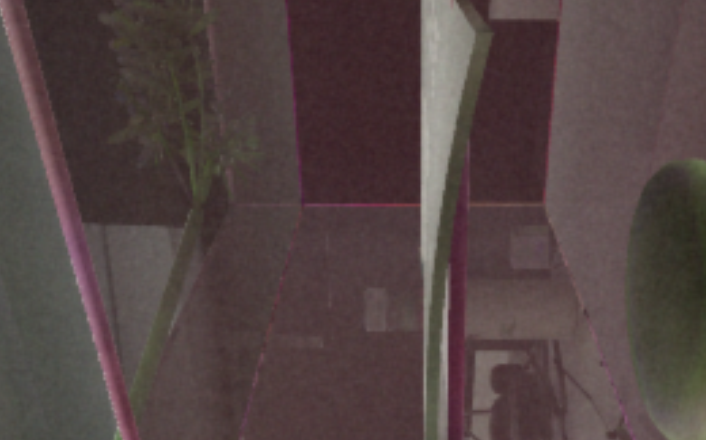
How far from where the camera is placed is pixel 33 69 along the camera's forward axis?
137 mm

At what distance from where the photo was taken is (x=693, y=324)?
0.180 meters

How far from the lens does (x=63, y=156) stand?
147 mm

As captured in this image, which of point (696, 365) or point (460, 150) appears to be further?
point (696, 365)

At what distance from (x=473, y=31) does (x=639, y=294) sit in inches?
6.13

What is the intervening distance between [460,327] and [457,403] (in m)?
0.022

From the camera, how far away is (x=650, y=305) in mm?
214

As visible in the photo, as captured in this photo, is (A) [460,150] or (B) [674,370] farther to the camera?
(B) [674,370]

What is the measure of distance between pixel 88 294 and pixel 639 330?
0.537ft

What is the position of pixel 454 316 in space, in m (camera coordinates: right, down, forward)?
(0.022, 0.021, 0.155)

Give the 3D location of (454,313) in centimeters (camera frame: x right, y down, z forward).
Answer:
(2.2, 2.0, 15.5)

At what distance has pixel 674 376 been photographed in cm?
19.4

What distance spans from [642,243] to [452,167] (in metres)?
0.142

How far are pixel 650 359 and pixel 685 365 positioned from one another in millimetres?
30

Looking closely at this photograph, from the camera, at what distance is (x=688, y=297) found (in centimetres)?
18.4

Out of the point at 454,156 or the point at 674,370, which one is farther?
the point at 674,370

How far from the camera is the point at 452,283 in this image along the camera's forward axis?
152 mm

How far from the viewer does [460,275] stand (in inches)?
5.92

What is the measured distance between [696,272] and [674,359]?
0.029 meters

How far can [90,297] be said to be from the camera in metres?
0.158

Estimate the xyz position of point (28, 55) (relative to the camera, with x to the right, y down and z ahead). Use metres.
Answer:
(-0.057, -0.029, 0.136)
